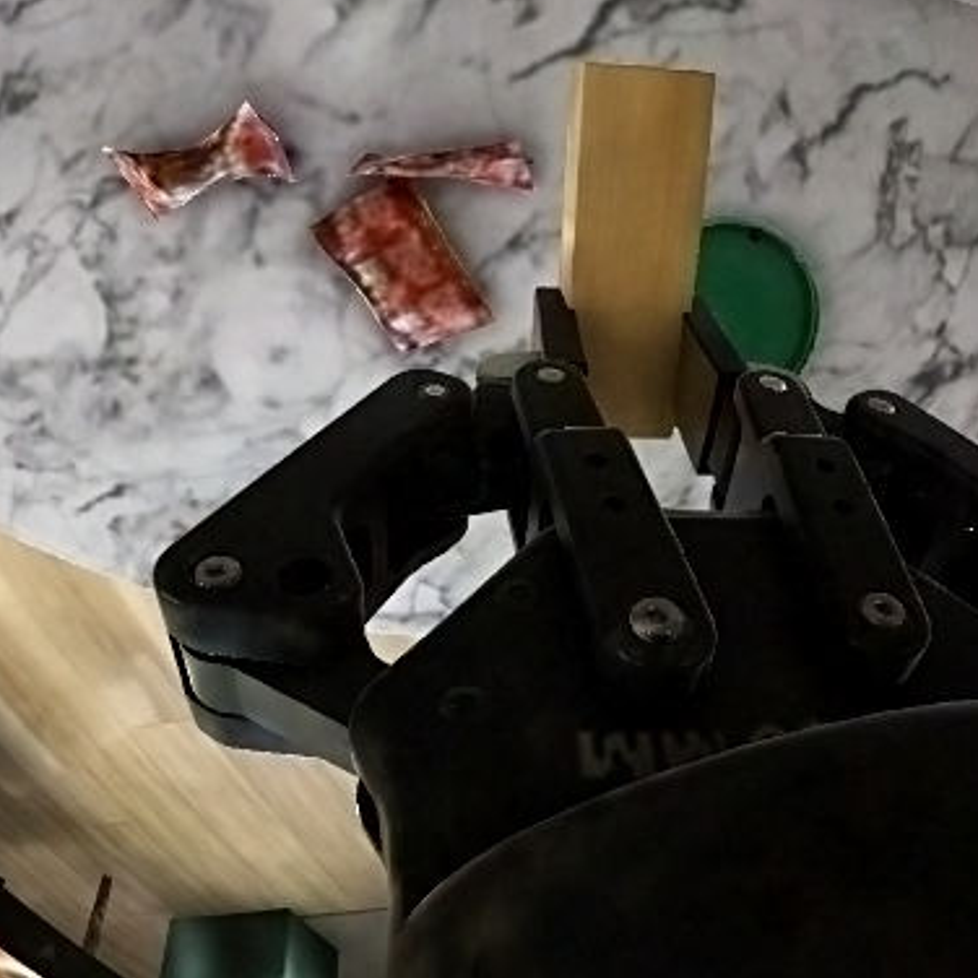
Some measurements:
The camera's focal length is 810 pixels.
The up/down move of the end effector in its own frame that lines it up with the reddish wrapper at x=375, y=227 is 1.2 cm down.
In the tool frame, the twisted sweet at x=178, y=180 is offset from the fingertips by 12.7 cm to the left, 1.1 cm up and 9.2 cm forward.
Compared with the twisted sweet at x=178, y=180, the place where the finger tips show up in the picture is lower.
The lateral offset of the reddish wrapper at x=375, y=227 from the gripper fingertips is 6.4 cm to the left.
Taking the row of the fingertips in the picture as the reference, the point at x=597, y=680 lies below it.
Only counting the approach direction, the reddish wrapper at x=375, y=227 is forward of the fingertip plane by 10.8 cm.
